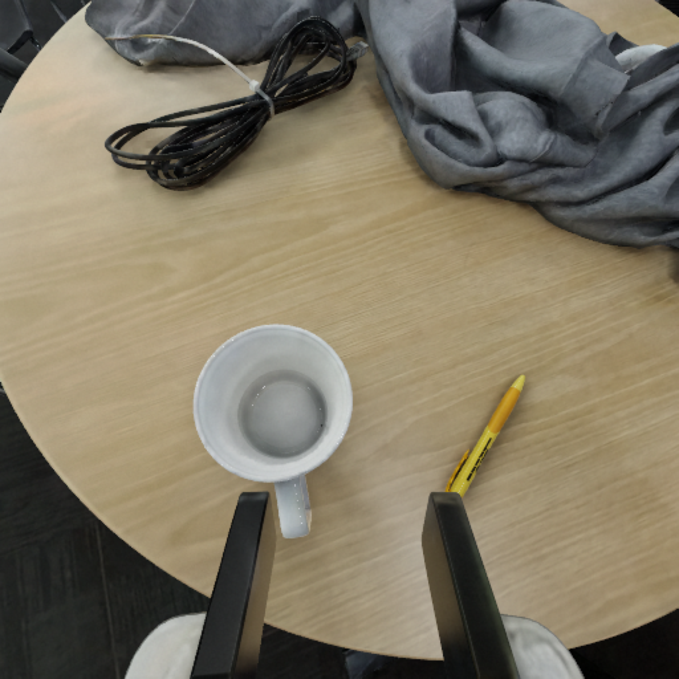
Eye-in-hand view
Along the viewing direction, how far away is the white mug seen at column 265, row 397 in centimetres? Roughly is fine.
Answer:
30
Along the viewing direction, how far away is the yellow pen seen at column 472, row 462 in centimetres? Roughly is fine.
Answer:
29
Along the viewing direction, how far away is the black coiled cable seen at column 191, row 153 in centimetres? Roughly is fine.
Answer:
33
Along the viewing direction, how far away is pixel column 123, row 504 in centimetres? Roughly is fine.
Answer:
27
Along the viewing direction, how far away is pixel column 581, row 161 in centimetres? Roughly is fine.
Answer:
34
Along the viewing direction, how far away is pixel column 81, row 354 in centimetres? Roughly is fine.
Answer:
31
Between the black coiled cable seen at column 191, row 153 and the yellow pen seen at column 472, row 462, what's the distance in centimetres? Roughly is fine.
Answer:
36
